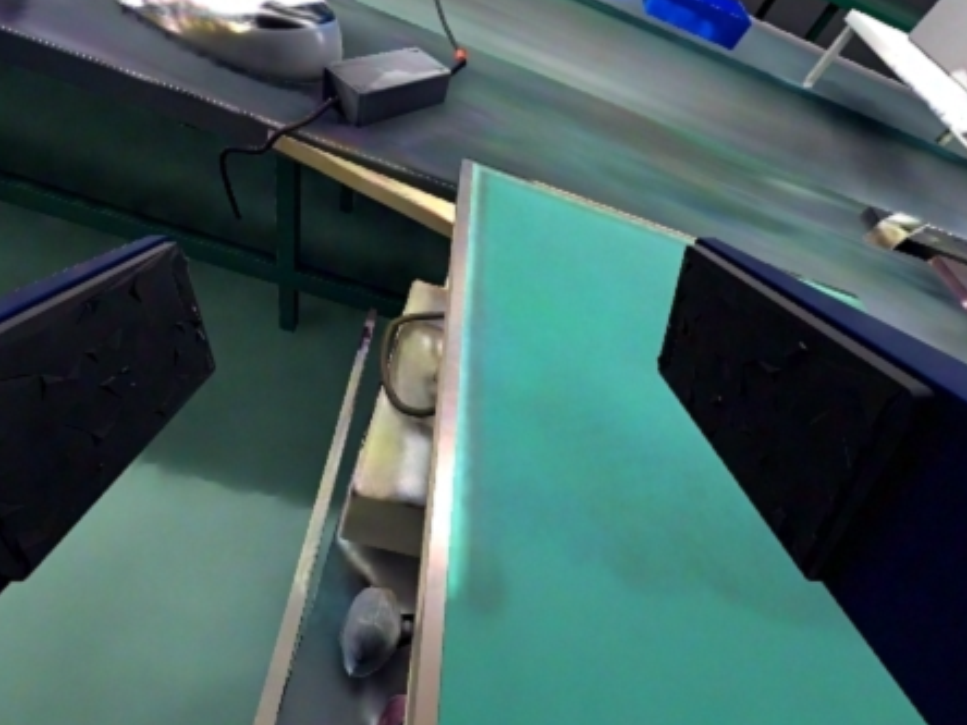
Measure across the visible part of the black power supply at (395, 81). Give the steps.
True span: about 7.5 cm
Edge pixels: (390, 52), (401, 115)
Span in the image = sqrt((401 - 390)^2 + (115 - 52)^2) = 64 px
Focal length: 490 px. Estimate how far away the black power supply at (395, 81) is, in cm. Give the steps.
Distance from the camera = focal length * true span / span in the image = 490 * 7.5 / 64 = 57.4 cm
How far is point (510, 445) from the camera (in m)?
0.302
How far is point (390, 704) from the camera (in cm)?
41.1
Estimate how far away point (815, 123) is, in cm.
108.1
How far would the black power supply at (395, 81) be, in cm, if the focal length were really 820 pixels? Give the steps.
Distance from the camera = focal length * true span / span in the image = 820 * 7.5 / 64 = 96.1 cm
